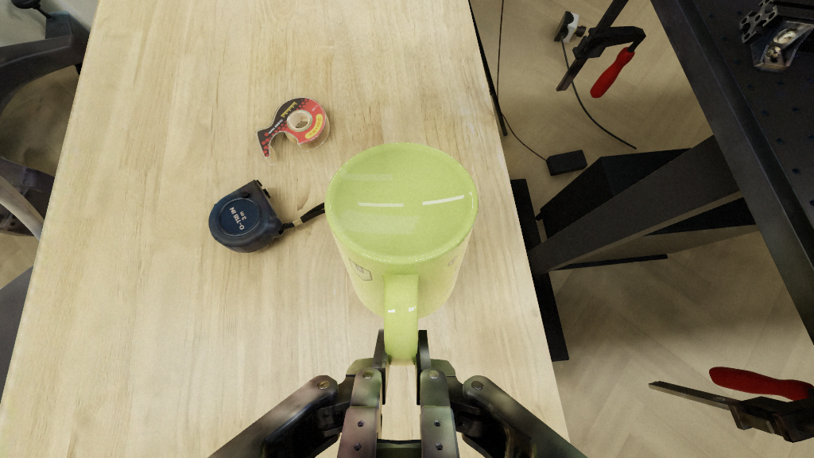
jaw alignment to the dark blue tape measure near x=241, y=231 = left by 6.1 in and up by 1.7 in
TCP approach offset of the dark blue tape measure near x=241, y=231 = 4.6 in
